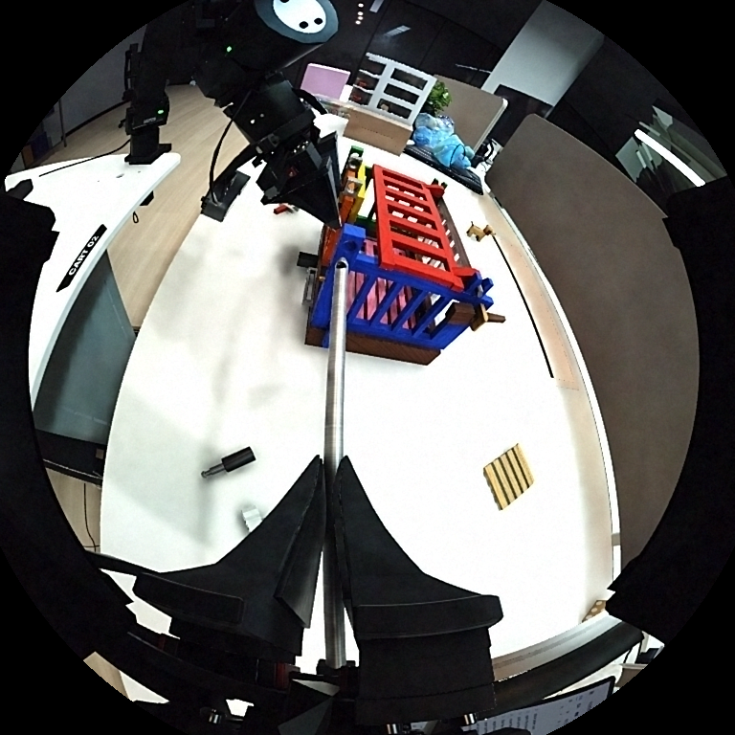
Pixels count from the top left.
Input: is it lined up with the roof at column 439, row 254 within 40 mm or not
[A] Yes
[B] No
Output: B
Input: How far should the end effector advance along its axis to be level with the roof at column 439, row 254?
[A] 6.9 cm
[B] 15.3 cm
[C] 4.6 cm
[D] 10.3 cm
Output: B
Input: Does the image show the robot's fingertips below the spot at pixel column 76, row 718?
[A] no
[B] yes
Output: A
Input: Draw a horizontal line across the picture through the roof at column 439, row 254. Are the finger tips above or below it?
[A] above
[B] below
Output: B
